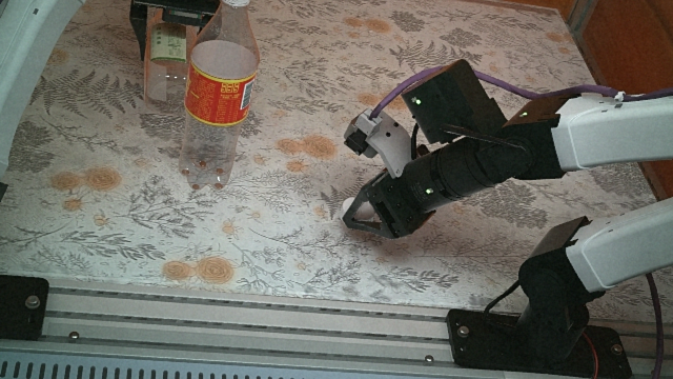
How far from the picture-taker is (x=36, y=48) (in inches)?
32.01

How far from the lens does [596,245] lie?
87.3 cm

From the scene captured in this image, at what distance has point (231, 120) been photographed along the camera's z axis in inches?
39.41

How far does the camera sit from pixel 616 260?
86.9 centimetres

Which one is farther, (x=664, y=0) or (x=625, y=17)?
(x=625, y=17)

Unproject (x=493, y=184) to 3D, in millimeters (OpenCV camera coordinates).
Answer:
(155, -5, 922)

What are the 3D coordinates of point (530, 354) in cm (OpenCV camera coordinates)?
(20.2, 17.1, 97.3)

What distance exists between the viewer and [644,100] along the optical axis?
2.651ft

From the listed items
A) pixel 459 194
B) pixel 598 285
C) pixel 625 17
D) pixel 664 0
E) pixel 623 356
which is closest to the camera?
pixel 598 285

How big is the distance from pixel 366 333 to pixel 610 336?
0.281m

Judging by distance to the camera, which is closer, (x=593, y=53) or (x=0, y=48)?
(x=0, y=48)

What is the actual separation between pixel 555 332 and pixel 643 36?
698 mm

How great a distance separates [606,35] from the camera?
158.2 centimetres

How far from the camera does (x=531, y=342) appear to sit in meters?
0.966

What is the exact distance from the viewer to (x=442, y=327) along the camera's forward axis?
3.264 feet

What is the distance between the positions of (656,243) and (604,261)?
2.13 inches

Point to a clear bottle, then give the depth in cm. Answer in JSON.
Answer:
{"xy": [205, 148], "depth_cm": 102.7}

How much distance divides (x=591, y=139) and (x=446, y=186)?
16.5cm
